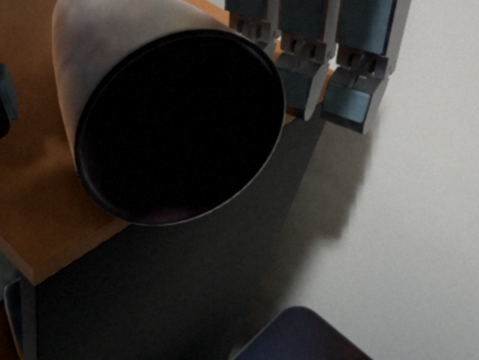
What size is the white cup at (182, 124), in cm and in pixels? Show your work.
Physical size ≈ 10.5 cm
Edge pixels: (53, 60), (264, 166)
Size in the image = √((264 − 53)² + (166 − 60)²) = 236 px
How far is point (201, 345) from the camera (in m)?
0.481
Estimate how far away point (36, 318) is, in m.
0.234
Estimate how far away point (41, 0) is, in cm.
37.8
